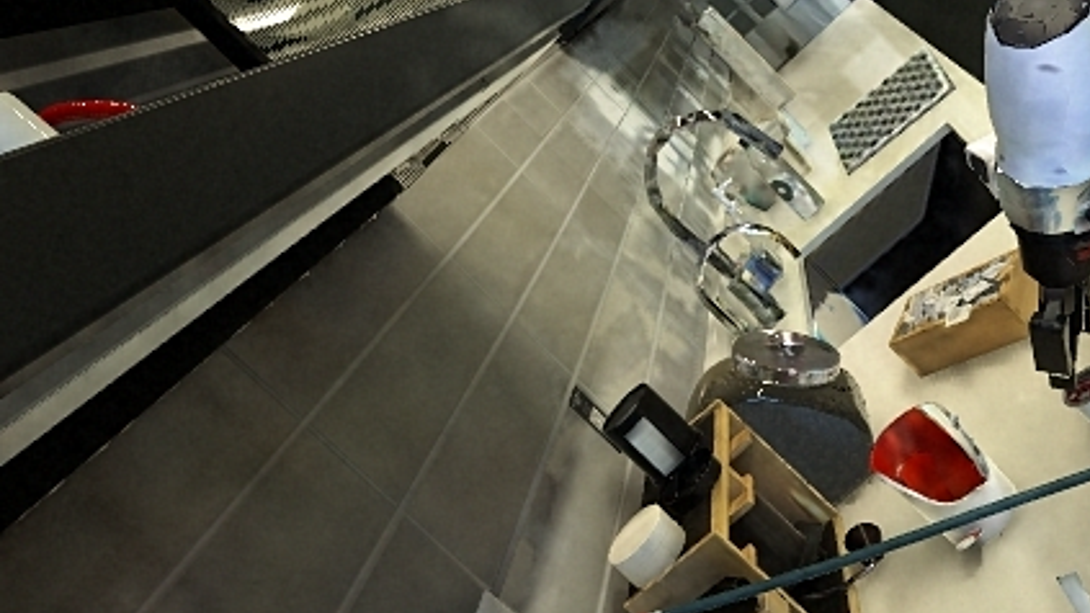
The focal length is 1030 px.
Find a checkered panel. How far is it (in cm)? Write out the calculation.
Pixel: (867, 124)
Endpoints: (837, 150), (940, 66)
Span in pixels = √((940 − 837)² + (150 − 66)²) = 133 px
Real span ≈ 28.2 cm
Distance = focal length × real span / span in pixels = 1030 × 28.2 / 133 = 218.4 cm
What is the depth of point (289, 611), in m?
0.676
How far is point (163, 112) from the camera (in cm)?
33.8
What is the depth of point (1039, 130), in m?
0.740
